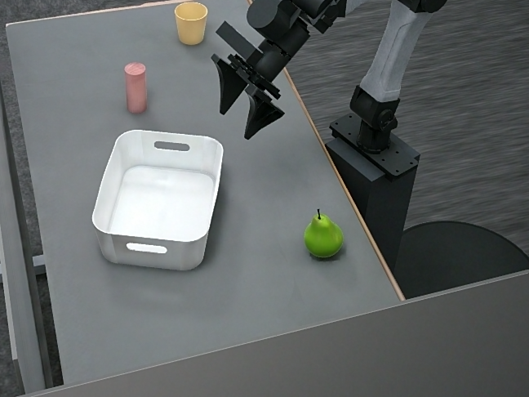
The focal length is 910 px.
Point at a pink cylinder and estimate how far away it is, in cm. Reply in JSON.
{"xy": [132, 88], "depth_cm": 191.5}
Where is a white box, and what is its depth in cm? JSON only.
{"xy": [133, 197], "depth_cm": 177.1}
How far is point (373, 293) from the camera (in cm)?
160.7
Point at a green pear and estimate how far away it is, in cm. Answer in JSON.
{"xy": [316, 234], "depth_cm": 162.7}
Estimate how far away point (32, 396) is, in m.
0.892
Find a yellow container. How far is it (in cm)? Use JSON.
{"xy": [196, 16], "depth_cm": 216.4}
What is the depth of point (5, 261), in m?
1.026
